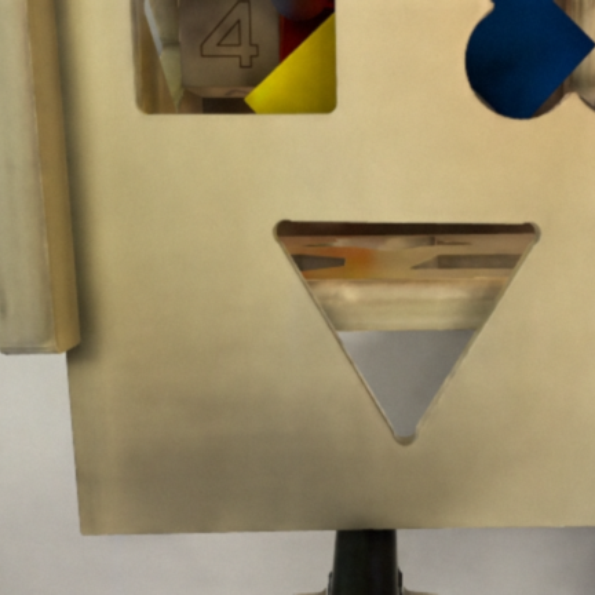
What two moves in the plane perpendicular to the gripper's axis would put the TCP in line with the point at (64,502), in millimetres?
left: 116 mm; down: 43 mm
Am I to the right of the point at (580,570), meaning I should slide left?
nope
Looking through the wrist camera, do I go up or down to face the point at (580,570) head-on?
down
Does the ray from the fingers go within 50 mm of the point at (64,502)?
nope
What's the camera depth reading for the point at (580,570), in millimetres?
287 mm
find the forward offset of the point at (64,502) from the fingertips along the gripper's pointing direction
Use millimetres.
116 mm
